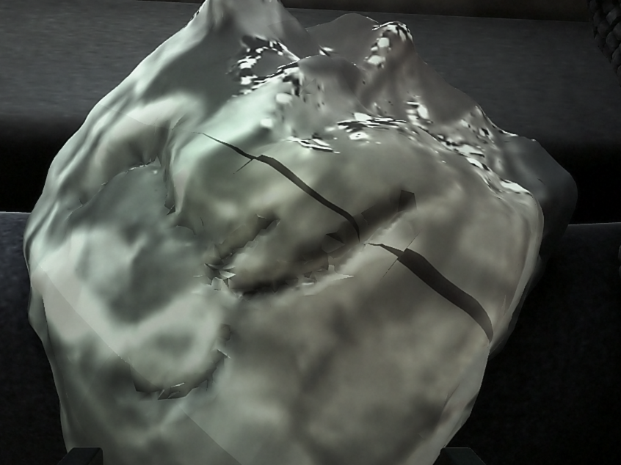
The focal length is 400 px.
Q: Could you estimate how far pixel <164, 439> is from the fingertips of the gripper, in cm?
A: ~4.0 centimetres
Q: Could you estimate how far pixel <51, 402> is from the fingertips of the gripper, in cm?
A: ~12.6 centimetres
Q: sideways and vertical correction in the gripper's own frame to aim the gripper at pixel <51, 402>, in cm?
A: 10.4 centimetres left; 1.6 centimetres down
